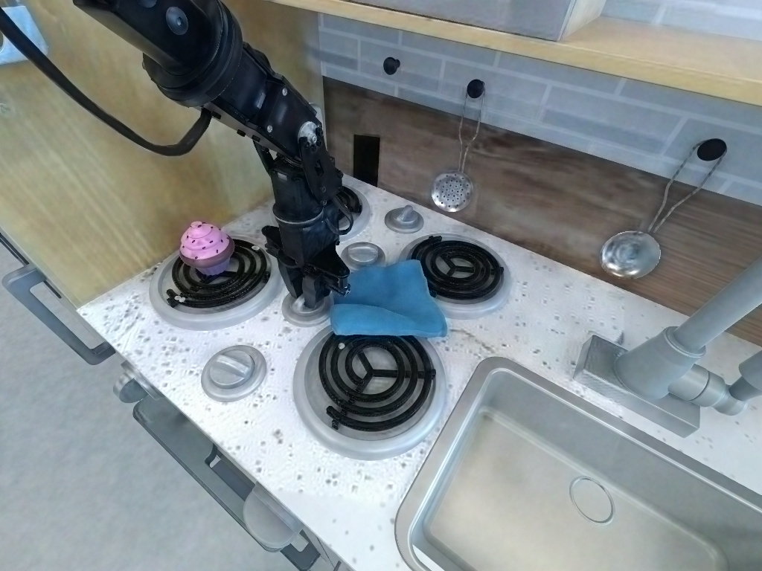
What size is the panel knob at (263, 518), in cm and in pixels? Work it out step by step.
Physical span: about 5.0 cm
Endpoints: (244, 501), (290, 543)
Apparent span = sqrt((290 - 244)^2 + (543 - 501)^2) = 62 px
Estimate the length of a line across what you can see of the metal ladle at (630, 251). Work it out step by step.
Physical span: about 5.2 cm
Endpoints: (630, 231), (630, 279)
Apparent span = 279 - 231 = 48 px
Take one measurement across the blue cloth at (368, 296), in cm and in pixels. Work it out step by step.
Physical span: about 10.9 cm
Endpoints: (331, 295), (433, 299)
Apparent span = sqrt((433 - 331)^2 + (299 - 295)^2) = 102 px
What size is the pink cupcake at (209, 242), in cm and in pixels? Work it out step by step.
Physical span: about 4.4 cm
Endpoints: (195, 267), (218, 228)
Apparent span = sqrt((218 - 195)^2 + (267 - 228)^2) = 45 px
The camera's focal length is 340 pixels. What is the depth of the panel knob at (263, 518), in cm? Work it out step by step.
Distance = focal length * physical span / apparent span = 340 * 5.0 / 62 = 27.4 cm
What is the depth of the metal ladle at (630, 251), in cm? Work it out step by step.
Distance = focal length * physical span / apparent span = 340 * 5.2 / 48 = 36.8 cm
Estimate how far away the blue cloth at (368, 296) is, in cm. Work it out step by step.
Distance = focal length * physical span / apparent span = 340 * 10.9 / 102 = 36.3 cm
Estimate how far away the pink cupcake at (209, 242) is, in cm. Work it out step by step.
Distance = focal length * physical span / apparent span = 340 * 4.4 / 45 = 33.2 cm
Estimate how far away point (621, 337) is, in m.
0.35
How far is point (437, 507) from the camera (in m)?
0.30
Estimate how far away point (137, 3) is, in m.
0.12
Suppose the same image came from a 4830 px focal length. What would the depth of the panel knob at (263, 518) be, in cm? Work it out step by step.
Distance = focal length * physical span / apparent span = 4830 * 5.0 / 62 = 389.5 cm
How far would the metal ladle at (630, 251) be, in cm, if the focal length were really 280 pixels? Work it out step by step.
Distance = focal length * physical span / apparent span = 280 * 5.2 / 48 = 30.3 cm
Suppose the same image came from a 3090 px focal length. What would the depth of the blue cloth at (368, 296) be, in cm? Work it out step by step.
Distance = focal length * physical span / apparent span = 3090 * 10.9 / 102 = 330.2 cm
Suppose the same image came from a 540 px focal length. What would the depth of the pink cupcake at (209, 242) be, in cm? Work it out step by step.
Distance = focal length * physical span / apparent span = 540 * 4.4 / 45 = 52.8 cm
